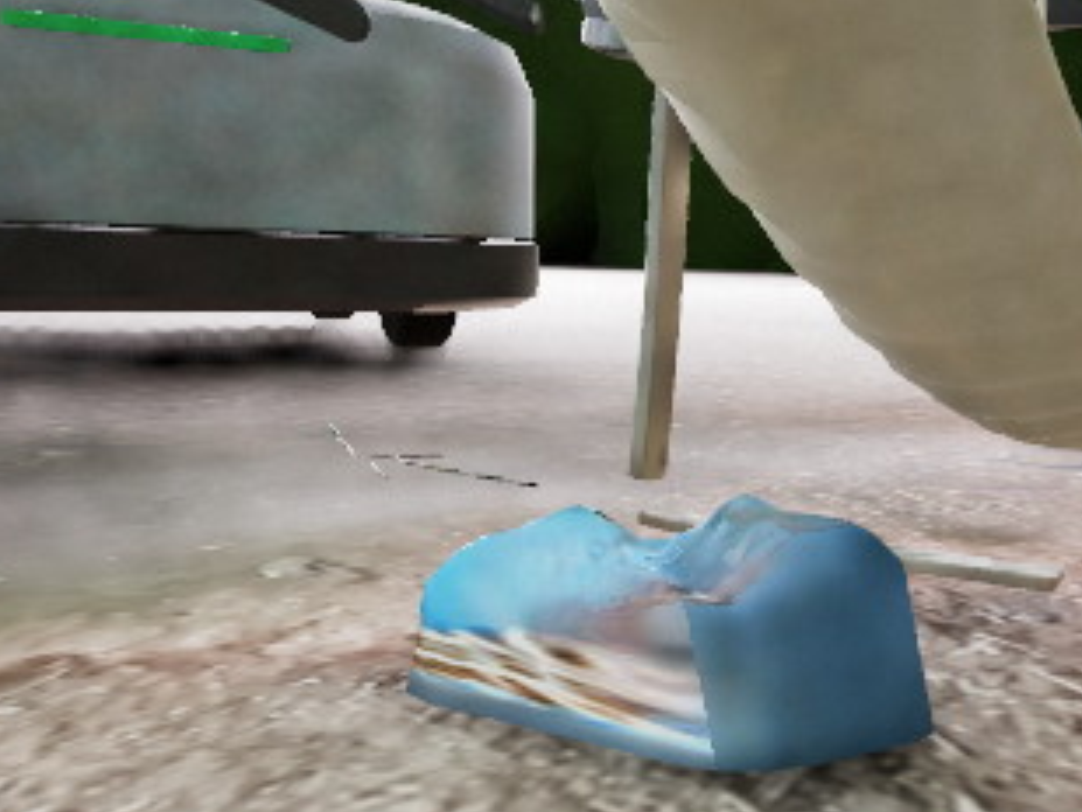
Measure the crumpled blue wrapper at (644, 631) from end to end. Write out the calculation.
Actual size ≈ 10.2 cm
Endpoints: (421, 631), (917, 631)
Apparent size = 917 - 421 = 496 px
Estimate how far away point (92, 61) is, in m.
0.688
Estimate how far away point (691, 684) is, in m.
0.198
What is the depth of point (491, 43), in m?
0.844
